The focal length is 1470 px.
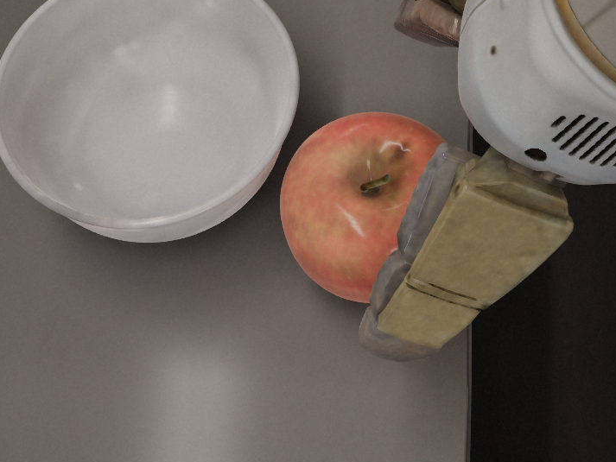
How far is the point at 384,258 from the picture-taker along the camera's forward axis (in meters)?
0.574

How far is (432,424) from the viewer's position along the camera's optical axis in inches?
23.92

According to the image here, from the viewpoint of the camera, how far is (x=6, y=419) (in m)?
0.625

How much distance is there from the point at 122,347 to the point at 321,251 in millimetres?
109

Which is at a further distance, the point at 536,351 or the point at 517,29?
the point at 536,351

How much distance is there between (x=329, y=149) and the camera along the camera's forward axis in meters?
0.587

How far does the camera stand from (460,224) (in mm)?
500

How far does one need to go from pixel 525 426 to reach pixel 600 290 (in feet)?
0.321

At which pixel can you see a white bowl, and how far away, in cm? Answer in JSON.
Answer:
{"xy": [78, 129], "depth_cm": 66.2}

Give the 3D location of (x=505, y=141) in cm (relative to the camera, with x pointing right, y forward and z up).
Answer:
(6.4, 47.4, 2.9)

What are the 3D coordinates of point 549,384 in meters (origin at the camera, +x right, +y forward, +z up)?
(0.141, 0.860, -0.090)

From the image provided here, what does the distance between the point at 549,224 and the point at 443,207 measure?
37 mm

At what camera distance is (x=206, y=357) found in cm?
62.9

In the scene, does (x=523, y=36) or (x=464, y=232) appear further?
(x=464, y=232)

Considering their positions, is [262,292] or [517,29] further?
[262,292]

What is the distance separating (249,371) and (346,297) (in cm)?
5.6

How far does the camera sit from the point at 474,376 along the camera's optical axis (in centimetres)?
86.6

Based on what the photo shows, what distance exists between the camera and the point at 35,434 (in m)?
0.620
